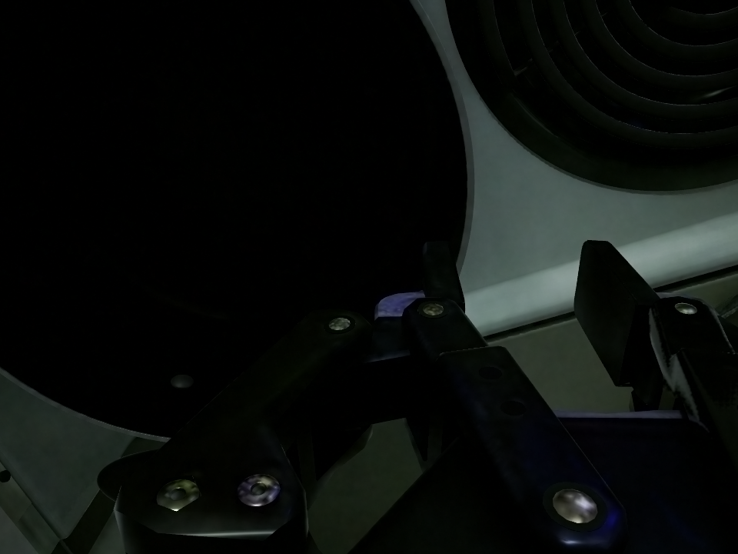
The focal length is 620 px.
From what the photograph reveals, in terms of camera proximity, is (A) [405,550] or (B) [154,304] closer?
(A) [405,550]

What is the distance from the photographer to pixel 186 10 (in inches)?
11.55

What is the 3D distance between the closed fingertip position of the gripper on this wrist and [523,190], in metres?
0.181

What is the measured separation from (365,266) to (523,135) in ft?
0.357

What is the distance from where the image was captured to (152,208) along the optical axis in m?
0.337

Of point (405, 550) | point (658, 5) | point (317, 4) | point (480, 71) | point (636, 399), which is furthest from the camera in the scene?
point (658, 5)

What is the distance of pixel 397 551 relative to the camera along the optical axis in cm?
7.3

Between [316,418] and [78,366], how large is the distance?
0.208m

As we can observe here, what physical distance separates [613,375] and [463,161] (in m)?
0.108

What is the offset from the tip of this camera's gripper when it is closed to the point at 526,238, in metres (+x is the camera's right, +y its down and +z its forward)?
(0.050, -0.020, 0.181)

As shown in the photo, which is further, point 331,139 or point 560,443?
point 331,139

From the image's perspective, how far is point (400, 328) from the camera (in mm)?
127

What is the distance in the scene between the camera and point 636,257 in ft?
1.132

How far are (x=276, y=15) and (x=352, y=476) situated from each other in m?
0.291

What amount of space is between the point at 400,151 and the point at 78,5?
0.169 m

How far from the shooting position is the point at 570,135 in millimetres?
330

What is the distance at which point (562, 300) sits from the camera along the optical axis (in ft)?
1.152

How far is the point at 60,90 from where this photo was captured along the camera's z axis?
0.314m

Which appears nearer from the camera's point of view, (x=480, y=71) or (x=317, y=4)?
(x=317, y=4)

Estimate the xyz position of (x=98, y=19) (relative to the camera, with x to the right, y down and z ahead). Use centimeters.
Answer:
(-13.0, -12.3, 29.8)

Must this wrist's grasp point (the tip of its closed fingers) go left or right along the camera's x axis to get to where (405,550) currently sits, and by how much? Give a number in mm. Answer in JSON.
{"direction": "left", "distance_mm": 34}

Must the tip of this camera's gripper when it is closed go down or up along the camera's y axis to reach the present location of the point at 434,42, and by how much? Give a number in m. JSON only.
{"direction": "up", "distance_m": 0.072}

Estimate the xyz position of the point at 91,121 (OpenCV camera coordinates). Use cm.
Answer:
(-14.3, -7.9, 31.9)

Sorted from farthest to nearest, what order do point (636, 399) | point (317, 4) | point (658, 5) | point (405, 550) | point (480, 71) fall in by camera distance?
point (658, 5) > point (480, 71) > point (317, 4) > point (636, 399) > point (405, 550)

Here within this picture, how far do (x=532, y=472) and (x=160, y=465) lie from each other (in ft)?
0.158

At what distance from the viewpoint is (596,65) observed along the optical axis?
342 millimetres

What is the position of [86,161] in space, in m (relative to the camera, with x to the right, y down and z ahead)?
(-0.149, -0.061, 0.329)
